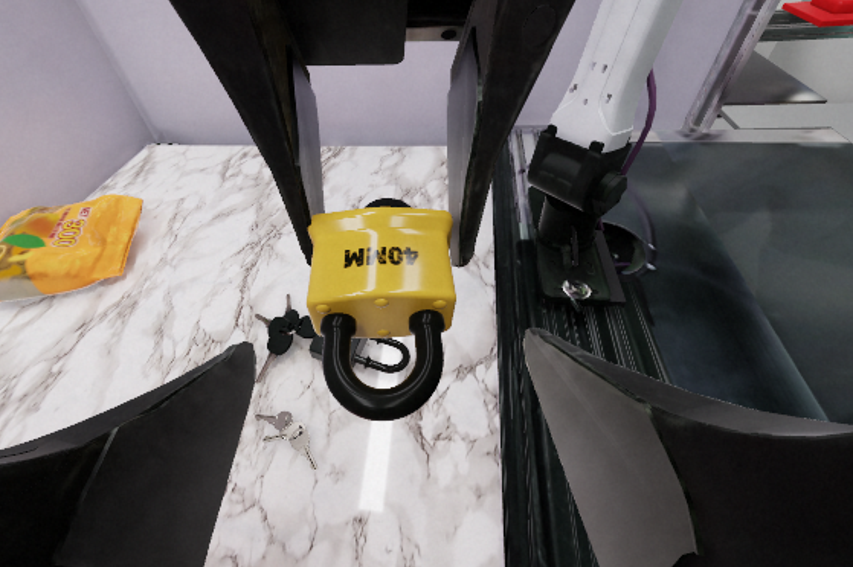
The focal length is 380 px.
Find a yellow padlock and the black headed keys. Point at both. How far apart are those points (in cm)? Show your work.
Yellow padlock: at (360, 262), depth ~ 11.3 cm
Black headed keys: at (286, 323), depth ~ 42.5 cm
Difference across the image ~ 13.8 cm
Depth difference = 42.5 - 11.3 = 31.2 cm
Distance = sqrt(difference across the image**2 + depth difference**2) = sqrt(13.8**2 + 31.2**2) = 34.1 cm
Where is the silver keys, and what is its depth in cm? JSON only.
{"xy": [299, 442], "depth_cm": 35.0}
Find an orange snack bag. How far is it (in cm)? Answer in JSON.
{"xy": [52, 262], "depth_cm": 48.5}
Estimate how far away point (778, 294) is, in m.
0.416
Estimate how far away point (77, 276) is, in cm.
49.8
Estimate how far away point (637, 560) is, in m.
0.083
